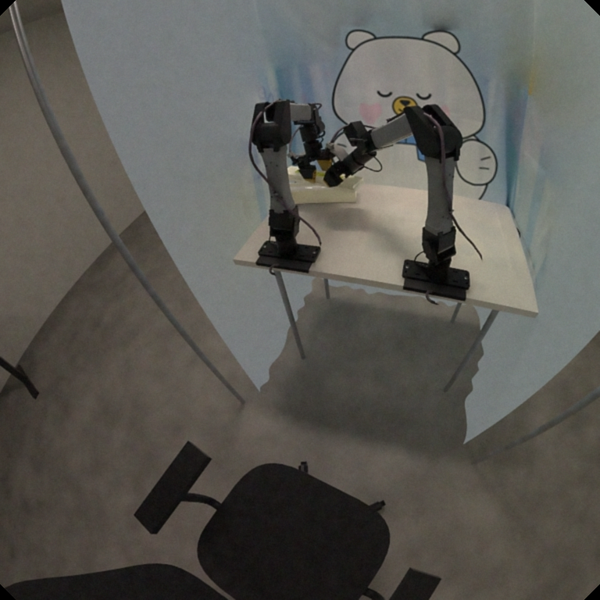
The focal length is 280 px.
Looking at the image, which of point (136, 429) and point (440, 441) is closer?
point (440, 441)

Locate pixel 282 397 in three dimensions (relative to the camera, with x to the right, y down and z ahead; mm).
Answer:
(-88, 485, 1364)

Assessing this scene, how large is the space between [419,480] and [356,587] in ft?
2.115

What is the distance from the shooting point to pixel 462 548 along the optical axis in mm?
725

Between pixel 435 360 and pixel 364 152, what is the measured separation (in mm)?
1090

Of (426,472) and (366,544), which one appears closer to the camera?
(366,544)

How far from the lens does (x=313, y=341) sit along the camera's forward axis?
1.549 m

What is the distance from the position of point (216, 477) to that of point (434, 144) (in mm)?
1482

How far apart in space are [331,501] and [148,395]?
1.285 metres

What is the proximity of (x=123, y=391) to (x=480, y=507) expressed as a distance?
2038 mm

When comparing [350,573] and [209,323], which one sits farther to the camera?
[209,323]

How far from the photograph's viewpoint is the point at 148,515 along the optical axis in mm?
472

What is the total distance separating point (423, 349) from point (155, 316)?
1769mm

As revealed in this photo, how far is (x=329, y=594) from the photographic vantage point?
1.477 feet

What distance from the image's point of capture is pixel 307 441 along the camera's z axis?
3.933 feet

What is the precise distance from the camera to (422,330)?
4.830 ft

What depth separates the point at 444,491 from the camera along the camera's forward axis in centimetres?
92.1

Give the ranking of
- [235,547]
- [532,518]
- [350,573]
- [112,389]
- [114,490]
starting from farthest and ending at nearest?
[112,389]
[114,490]
[532,518]
[235,547]
[350,573]

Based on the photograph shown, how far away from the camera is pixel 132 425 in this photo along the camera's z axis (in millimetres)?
1343

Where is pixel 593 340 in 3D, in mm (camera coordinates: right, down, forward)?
(1910, 262, 1134)

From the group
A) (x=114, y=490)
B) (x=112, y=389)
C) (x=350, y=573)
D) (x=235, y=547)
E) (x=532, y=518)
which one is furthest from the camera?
(x=112, y=389)

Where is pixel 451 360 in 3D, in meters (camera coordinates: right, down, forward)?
(0.790, 0.316, 1.323)

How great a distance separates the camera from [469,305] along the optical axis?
4.968 ft
